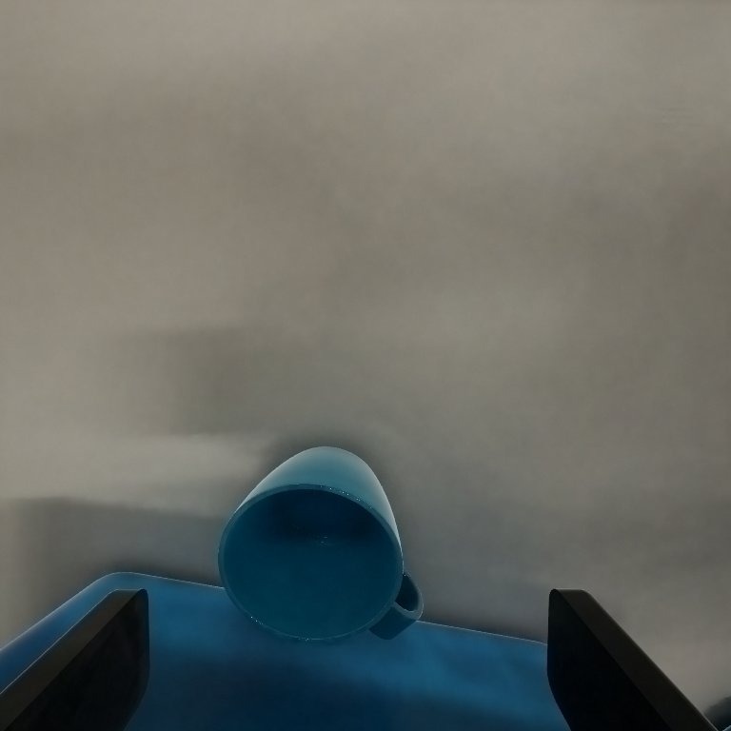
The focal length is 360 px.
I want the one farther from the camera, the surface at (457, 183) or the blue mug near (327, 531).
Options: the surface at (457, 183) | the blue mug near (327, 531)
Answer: the blue mug near (327, 531)
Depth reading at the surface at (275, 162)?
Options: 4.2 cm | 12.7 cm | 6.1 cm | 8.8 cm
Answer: 12.7 cm
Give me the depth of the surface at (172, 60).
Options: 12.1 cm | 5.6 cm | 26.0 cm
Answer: 12.1 cm
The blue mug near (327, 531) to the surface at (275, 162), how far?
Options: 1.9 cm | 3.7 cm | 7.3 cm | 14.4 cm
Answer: 14.4 cm
